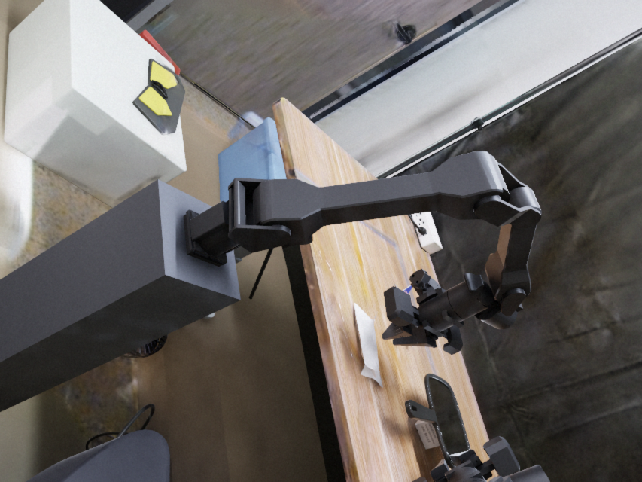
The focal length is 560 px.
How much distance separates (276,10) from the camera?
96.88 inches

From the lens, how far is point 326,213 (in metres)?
0.699

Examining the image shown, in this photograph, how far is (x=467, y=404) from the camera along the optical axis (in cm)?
143.0

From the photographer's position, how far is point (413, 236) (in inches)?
64.91

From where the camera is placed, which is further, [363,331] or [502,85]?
[502,85]

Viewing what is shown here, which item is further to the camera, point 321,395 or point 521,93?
point 521,93

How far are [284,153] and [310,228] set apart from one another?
0.474 meters

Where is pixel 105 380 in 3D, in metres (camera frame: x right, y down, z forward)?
(-0.616, 0.400, 1.585)

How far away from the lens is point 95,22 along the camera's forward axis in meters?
1.703

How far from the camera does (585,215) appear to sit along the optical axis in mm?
1498

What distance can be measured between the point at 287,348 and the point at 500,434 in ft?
3.889

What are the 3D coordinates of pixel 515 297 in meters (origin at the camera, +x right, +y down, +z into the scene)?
(0.305, 0.088, 0.880)

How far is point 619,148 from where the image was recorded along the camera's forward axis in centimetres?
149.9

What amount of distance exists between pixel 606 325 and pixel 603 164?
43.0 centimetres

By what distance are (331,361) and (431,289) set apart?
218mm

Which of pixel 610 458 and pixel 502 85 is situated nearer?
pixel 610 458

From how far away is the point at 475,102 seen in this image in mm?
2643
